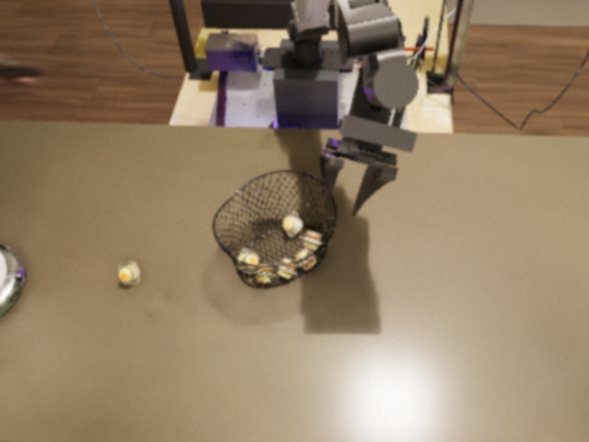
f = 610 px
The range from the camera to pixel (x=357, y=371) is 35.3 inches.
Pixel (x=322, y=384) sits 35.0 inches from the camera.
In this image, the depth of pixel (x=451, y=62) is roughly 58.3 inches.
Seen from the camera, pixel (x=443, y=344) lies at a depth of 36.1 inches.
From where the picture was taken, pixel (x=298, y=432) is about 33.4 inches away.
